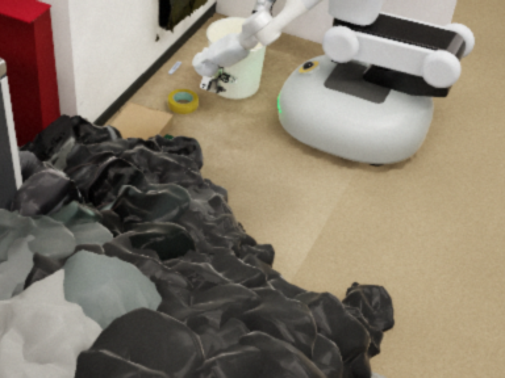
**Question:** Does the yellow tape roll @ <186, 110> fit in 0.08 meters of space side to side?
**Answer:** No

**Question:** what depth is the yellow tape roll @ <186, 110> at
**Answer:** Approximately 3.57 meters

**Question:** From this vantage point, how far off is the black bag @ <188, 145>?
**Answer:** Approximately 3.29 meters

